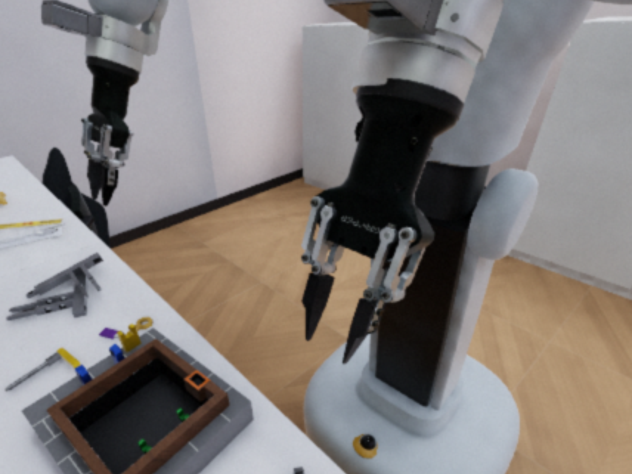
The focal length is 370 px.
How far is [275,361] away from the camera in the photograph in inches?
58.93

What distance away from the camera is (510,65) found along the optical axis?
0.501 metres

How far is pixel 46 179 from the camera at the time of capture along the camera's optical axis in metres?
1.317

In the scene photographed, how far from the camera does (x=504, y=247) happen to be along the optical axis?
1.970 ft

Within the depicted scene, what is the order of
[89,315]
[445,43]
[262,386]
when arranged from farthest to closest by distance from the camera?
1. [262,386]
2. [89,315]
3. [445,43]

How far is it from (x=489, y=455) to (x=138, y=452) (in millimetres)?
868

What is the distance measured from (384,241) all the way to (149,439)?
38.7 centimetres

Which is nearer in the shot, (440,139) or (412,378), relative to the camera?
(440,139)

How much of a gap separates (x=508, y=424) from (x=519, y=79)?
886 millimetres

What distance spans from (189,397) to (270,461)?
0.471ft

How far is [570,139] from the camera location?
1.883 m

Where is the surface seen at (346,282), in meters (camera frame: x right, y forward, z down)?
(0.137, 1.996, 0.267)

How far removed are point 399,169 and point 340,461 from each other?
3.042ft

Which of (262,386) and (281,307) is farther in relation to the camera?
(281,307)

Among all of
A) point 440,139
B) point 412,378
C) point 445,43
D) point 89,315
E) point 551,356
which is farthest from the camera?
point 551,356

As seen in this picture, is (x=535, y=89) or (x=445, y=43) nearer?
(x=445, y=43)

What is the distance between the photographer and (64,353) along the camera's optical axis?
52.6 cm

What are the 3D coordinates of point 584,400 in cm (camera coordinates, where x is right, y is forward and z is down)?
(94.9, 138.8, 60.9)

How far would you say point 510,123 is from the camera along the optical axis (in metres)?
0.557

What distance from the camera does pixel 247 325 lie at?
5.515 ft

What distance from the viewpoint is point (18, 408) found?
45.2 cm

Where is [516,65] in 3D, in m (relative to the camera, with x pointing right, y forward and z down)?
(0.231, 0.503, -0.196)

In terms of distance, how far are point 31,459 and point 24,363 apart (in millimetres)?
185
